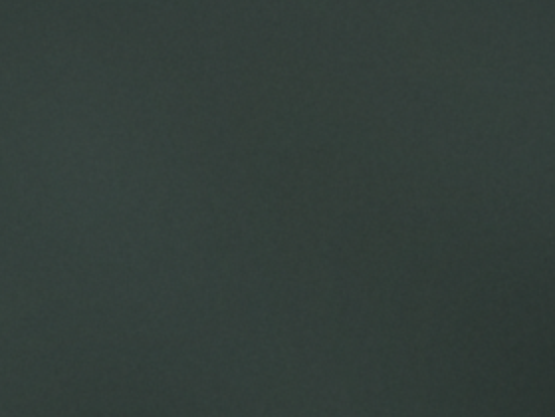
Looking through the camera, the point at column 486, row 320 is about 64.8 cm away.
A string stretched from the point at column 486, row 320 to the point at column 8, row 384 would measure 16.8 cm.
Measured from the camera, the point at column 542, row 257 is 63.4 cm away.
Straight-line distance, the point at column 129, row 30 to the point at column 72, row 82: 2.7 cm.
